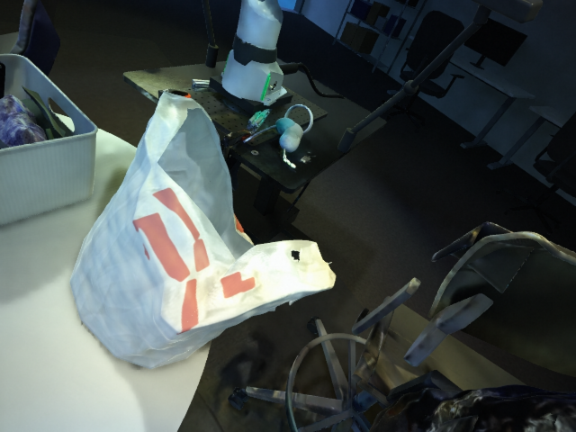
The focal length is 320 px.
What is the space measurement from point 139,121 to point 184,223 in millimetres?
2043

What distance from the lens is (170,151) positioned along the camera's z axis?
1.981 ft

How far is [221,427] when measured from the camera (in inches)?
42.89

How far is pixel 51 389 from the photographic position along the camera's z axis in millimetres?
421

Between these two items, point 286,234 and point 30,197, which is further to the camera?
point 286,234

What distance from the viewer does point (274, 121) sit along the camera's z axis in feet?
3.19

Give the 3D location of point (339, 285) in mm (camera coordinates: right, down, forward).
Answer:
(276, 372, 1711)

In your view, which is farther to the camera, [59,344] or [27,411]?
[59,344]

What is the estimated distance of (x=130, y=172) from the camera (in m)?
0.49

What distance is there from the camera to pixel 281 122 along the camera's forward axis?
901 millimetres

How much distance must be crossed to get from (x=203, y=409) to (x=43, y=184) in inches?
36.34

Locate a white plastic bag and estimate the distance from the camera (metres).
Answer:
[144, 293], 0.420 metres

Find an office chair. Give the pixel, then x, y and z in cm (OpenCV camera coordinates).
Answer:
(485, 289), at (28.6, 10.6, 46.5)

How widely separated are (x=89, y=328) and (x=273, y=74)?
758 mm

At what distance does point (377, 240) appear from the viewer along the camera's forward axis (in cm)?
208.9

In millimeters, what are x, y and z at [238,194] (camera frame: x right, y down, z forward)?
(-257, -109, 1648)

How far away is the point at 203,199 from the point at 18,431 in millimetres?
436

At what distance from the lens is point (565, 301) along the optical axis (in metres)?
0.42

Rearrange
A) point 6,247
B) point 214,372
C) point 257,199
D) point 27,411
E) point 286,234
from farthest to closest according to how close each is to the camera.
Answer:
1. point 286,234
2. point 257,199
3. point 214,372
4. point 6,247
5. point 27,411
